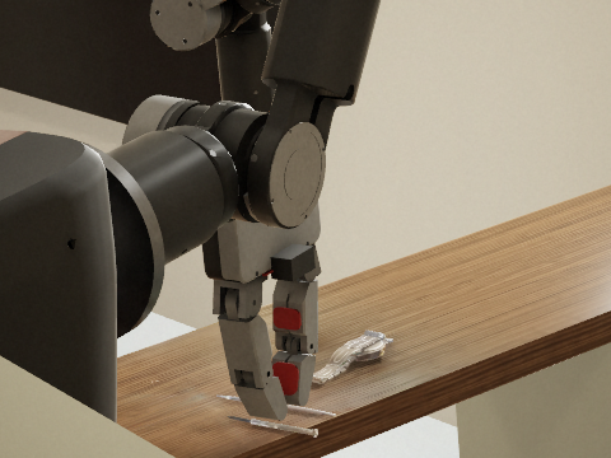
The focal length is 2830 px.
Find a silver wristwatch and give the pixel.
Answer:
(343,358)

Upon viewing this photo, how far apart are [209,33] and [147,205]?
38.0cm

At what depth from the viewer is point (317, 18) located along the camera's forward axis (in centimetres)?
233.8

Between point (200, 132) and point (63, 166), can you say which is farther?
point (200, 132)

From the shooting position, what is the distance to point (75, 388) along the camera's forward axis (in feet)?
6.823

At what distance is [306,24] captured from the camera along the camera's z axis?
7.674 ft

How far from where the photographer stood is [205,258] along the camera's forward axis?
263.5cm

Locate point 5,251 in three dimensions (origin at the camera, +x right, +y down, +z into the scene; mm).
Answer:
(-211, 16, 1991)

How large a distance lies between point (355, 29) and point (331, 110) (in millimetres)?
79

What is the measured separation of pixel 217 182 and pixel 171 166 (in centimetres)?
5.0

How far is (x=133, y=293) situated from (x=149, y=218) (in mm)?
64

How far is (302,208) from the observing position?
2.374 m

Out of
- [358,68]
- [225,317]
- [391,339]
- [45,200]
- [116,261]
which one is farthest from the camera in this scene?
[391,339]

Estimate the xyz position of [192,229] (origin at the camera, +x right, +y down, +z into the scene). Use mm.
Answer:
(-91, 1, 2273)

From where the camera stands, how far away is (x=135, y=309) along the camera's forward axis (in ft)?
7.198

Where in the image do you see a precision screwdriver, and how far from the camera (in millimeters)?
[289, 428], 2746 millimeters

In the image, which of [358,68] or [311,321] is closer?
[358,68]

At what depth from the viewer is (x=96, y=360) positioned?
2.101 m

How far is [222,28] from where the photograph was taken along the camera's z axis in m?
2.536
